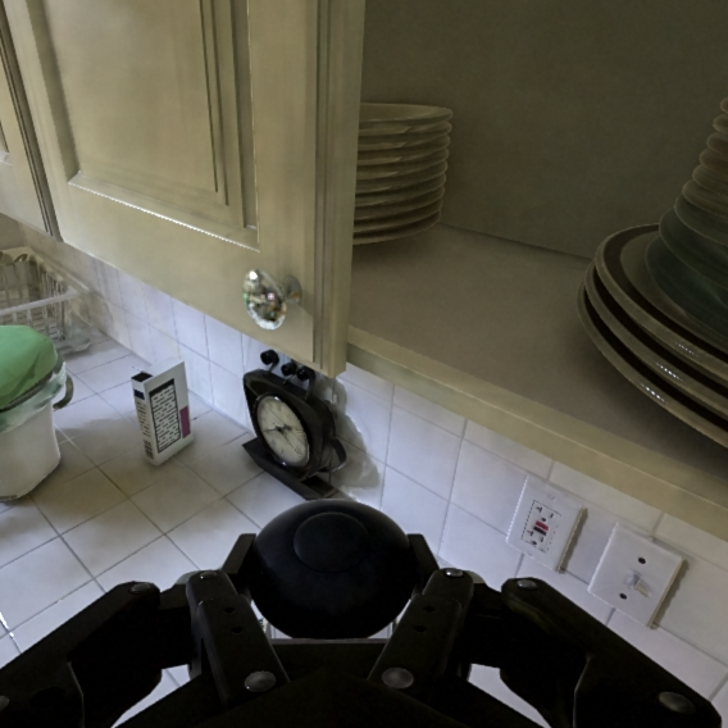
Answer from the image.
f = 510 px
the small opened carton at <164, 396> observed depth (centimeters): 86.8
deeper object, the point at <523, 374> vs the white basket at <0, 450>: white basket at <0, 450>
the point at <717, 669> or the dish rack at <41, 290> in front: point at <717, 669>
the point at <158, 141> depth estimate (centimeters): 33.2
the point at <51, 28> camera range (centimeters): 37.8
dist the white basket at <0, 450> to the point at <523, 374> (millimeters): 784
